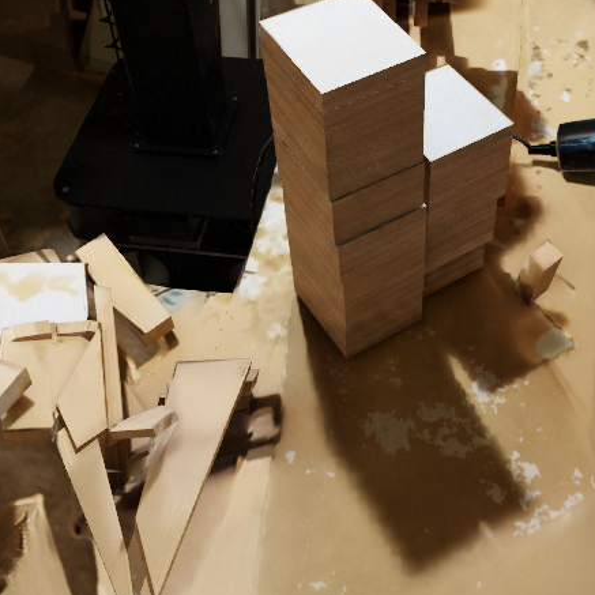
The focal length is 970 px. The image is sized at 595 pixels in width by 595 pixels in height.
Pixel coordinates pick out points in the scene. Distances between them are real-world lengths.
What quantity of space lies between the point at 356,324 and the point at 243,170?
2.770ft

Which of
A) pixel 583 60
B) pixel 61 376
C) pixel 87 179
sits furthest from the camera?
pixel 87 179

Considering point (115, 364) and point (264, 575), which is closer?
point (264, 575)

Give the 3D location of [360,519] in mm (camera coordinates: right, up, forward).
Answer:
(63, -222, 986)

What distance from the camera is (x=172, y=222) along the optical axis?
5.979ft

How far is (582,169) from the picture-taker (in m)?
1.240

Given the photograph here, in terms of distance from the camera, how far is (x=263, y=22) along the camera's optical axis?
866 millimetres

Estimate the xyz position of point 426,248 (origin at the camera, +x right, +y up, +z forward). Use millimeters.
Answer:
(142, 54, 1056)

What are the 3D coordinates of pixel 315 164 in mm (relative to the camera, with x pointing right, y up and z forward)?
(16, 124, 893)

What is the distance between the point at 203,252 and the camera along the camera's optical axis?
1.863 m

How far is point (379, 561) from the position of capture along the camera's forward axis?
37.69 inches

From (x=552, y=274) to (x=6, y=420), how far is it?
0.625 m

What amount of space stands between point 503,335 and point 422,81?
1.237 ft

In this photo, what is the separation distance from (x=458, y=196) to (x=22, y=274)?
50.0cm

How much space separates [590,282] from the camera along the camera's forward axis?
45.21 inches

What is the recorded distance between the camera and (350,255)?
37.89 inches

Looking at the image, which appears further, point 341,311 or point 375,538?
point 341,311

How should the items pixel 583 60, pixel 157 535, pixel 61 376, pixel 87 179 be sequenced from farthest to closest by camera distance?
pixel 87 179, pixel 583 60, pixel 61 376, pixel 157 535

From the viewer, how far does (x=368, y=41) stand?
2.749ft

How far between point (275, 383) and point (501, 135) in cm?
37.1

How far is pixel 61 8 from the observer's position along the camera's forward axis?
2709mm

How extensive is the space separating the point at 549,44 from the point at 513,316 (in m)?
0.530
